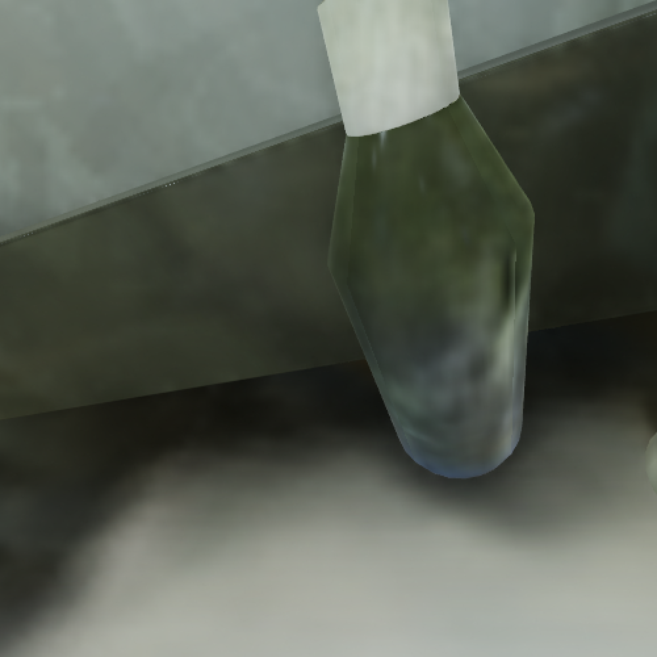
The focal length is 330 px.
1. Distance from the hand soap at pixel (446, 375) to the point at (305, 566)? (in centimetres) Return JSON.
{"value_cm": 8.7}
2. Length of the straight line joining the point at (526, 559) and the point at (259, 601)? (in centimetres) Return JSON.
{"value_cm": 8.8}
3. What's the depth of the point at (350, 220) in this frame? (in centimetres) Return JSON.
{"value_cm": 6.8}
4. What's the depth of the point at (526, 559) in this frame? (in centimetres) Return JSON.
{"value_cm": 8.3}
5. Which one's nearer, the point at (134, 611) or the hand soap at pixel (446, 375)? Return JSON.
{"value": "hand soap at pixel (446, 375)"}
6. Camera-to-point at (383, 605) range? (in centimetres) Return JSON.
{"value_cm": 9.0}
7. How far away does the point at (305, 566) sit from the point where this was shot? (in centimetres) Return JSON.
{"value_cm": 10.7}
